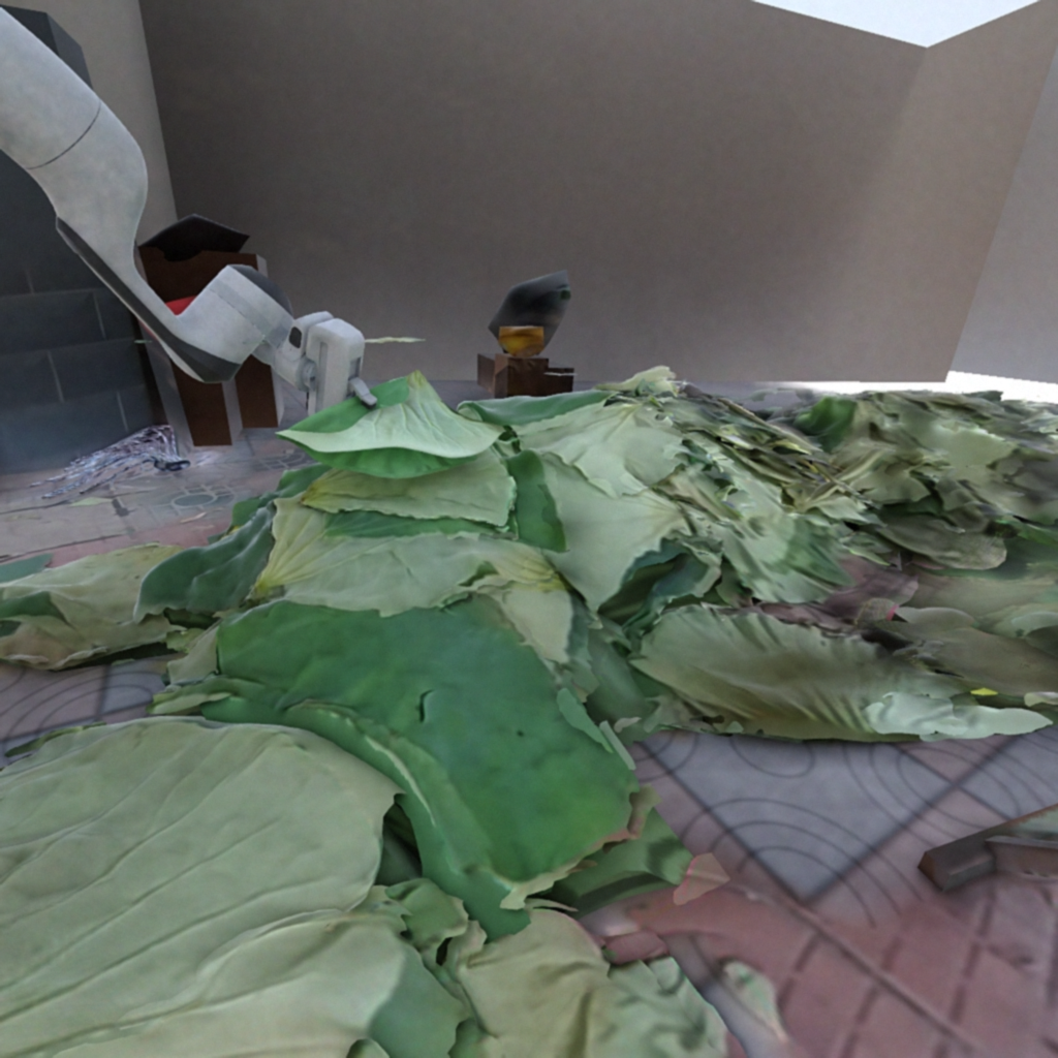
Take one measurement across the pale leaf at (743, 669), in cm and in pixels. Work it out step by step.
Actual size ≈ 41.5 cm
Edge pixels: (625, 659), (899, 683)
Apparent size = √((899 - 625)² + (683 - 659)²) = 275 px
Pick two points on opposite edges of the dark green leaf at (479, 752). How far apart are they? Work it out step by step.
Actual size ≈ 43.0 cm
Edge pixels: (288, 598), (598, 849)
Apparent size = √((598 - 288)² + (849 - 598)²) = 399 px
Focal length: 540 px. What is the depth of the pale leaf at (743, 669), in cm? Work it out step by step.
Depth = focal length × actual size / apparent size = 540 × 41.5 / 275 = 81.5 cm
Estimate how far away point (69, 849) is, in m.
0.393
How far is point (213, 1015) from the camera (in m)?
0.311
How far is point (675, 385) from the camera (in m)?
1.395
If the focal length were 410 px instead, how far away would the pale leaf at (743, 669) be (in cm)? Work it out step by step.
Depth = focal length × actual size / apparent size = 410 × 41.5 / 275 = 61.9 cm
